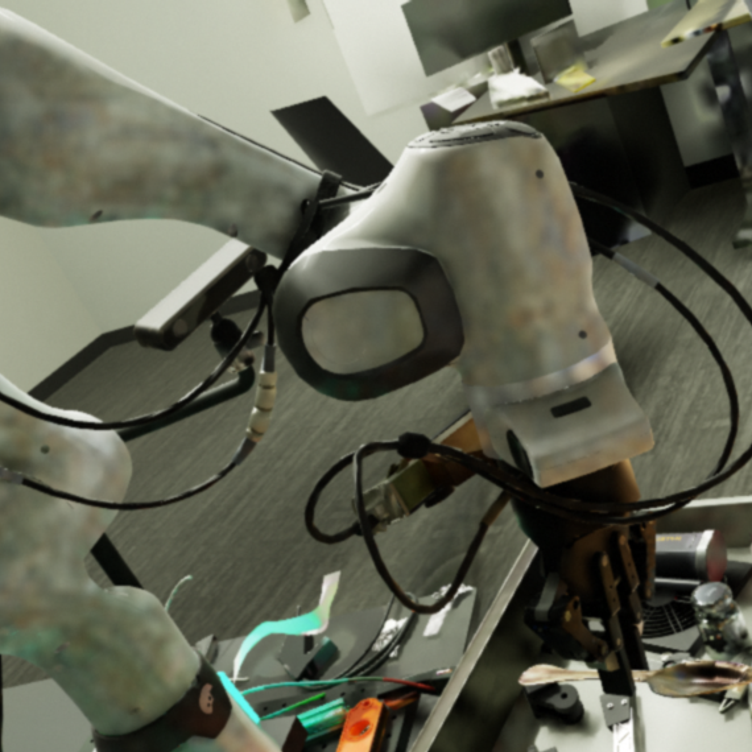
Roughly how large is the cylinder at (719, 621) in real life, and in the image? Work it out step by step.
Actual size: about 6.7 cm
Edges: (705, 583), (733, 658)
Size in the image = sqrt((733 - 705)^2 + (658 - 583)^2) = 80 px
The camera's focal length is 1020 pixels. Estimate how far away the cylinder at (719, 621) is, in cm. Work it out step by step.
Distance = focal length * actual size / size in the image = 1020 * 6.7 / 80 = 85.4 cm
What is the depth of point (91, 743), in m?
1.237
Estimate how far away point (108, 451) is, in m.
0.876
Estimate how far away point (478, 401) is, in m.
0.569
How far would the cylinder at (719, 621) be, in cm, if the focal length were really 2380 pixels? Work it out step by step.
Distance = focal length * actual size / size in the image = 2380 * 6.7 / 80 = 199.3 cm
